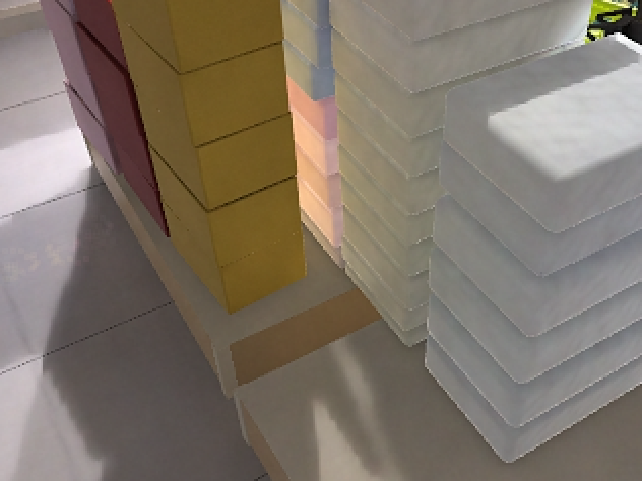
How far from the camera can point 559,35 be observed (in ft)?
4.46

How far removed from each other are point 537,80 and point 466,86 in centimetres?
12.2

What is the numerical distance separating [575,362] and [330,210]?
0.71 m

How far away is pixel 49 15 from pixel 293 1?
2.960 ft

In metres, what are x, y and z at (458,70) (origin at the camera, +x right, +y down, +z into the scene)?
(0.235, -0.292, 1.292)

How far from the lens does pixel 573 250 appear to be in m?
1.19

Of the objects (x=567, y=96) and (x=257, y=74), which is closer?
(x=567, y=96)

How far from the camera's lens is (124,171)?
2187 mm

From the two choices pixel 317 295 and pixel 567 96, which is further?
pixel 317 295

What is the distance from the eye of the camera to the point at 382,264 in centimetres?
166.3

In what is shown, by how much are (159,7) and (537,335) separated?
849 millimetres

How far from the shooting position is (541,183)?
1084 millimetres

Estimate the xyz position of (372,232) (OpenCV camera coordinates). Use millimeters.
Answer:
(113, -18, 1647)

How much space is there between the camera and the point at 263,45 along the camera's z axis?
4.763 ft

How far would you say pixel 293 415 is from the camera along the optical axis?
5.293ft

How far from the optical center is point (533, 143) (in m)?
1.11

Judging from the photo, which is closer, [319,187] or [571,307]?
[571,307]

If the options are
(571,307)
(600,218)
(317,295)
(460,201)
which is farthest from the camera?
(317,295)

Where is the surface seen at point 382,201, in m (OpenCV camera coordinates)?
(0.126, -0.078, 1.540)

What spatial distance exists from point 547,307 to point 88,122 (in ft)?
5.04

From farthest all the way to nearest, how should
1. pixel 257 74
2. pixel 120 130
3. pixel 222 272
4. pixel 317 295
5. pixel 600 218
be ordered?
pixel 120 130 → pixel 317 295 → pixel 222 272 → pixel 257 74 → pixel 600 218

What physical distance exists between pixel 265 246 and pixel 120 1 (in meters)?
0.59

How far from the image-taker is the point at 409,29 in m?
1.21
